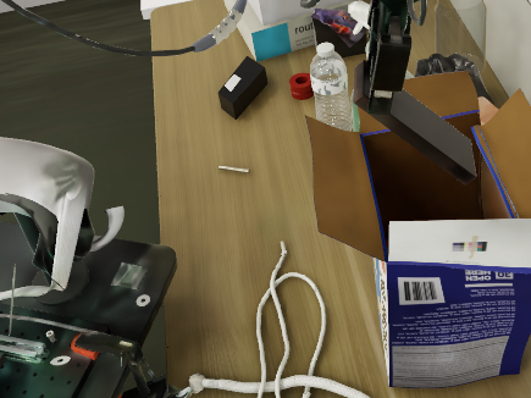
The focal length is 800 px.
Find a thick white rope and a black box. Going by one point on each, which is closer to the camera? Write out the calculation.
Thick white rope: pixel (349, 391), depth ≈ 102.5 cm
Black box: pixel (232, 100), depth ≈ 150.9 cm
Depths: 102.5 < 150.9
Closer: thick white rope
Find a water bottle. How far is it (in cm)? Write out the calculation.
Pixel: (330, 95)
Opposite edges: (313, 95), (347, 90)
Span in the image = √((347 - 313)² + (95 - 90)²) = 34 px
True span ≈ 5.8 cm
Depth = focal length × true span / span in the image = 800 × 5.8 / 34 = 136.5 cm
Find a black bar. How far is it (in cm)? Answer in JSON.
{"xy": [444, 148], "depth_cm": 80.7}
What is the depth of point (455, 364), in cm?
99.9
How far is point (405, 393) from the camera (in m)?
1.028
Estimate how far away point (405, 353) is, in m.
0.993
